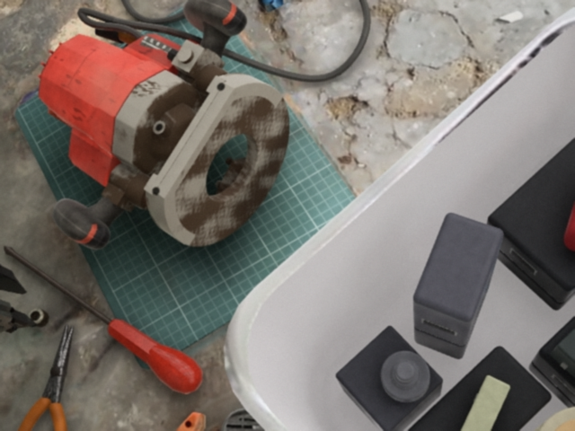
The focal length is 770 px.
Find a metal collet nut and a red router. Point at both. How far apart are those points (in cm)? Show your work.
Metal collet nut: at (41, 321), depth ≈ 80.1 cm
Red router: at (126, 122), depth ≈ 74.1 cm
Difference in the image plane ≈ 22.5 cm
Depth difference = 80.1 − 74.1 = 6.0 cm
Total distance = √(difference in the image plane² + depth difference²) = √(22.5² + 6.0²) = 23.3 cm
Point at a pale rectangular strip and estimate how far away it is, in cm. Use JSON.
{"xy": [490, 393], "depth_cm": 24.1}
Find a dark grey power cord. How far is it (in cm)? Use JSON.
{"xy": [110, 21], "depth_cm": 84.7}
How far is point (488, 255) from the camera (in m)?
0.236
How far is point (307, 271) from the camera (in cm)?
24.3
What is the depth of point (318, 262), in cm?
24.4
